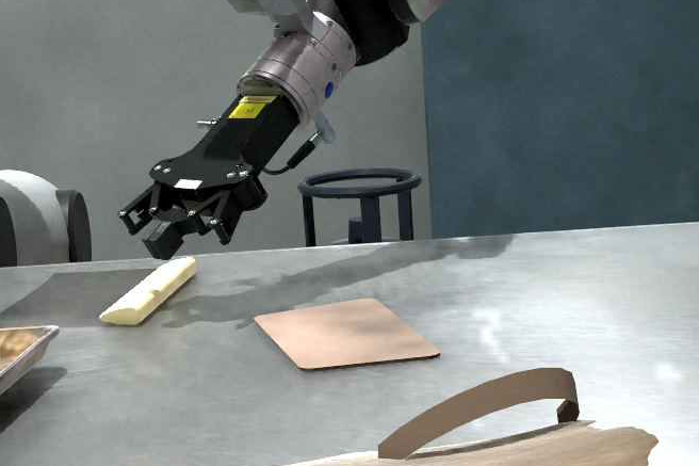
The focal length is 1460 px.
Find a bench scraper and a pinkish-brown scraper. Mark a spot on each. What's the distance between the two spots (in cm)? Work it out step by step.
Bench scraper: at (106, 289), depth ≈ 106.2 cm
Pinkish-brown scraper: at (313, 350), depth ≈ 87.7 cm
Gap in the image plane ≈ 16.7 cm
Depth gap = 106.2 - 87.7 = 18.5 cm
Total distance = √(gap in the image plane² + depth gap²) = √(16.7² + 18.5²) = 24.9 cm
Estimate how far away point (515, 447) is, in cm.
64.9
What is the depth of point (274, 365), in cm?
86.0
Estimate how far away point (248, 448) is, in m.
0.72
